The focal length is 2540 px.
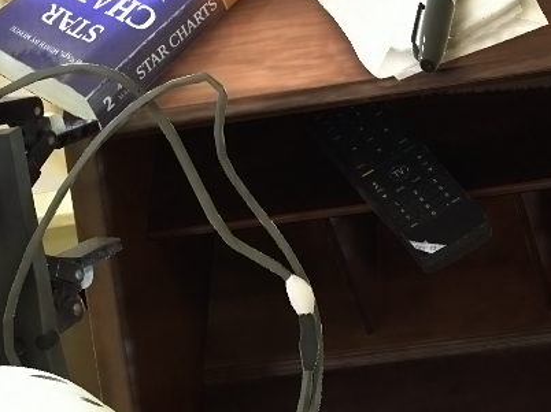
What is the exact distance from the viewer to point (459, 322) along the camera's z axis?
5.570 ft

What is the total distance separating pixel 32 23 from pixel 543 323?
1.287 feet

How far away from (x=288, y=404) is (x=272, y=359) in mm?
37

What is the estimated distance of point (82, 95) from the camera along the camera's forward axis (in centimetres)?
152.8

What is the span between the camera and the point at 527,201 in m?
1.616

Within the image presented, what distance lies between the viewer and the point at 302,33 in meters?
1.554

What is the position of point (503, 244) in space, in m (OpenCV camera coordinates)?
(0.155, 0.026, 1.731)

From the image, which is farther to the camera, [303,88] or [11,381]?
[303,88]

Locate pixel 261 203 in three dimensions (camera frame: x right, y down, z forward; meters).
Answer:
(-0.009, -0.002, 1.634)

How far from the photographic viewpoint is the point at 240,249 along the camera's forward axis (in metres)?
1.262

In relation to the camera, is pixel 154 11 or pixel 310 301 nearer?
pixel 310 301

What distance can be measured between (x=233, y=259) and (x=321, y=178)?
173mm

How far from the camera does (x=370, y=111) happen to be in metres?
1.626

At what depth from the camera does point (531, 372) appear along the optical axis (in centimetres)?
166.3

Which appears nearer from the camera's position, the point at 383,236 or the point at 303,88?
the point at 303,88

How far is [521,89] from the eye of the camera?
5.380 feet

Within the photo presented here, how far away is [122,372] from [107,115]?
159mm

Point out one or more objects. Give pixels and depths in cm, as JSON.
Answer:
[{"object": "black remote control", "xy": [399, 158], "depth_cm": 159.4}]
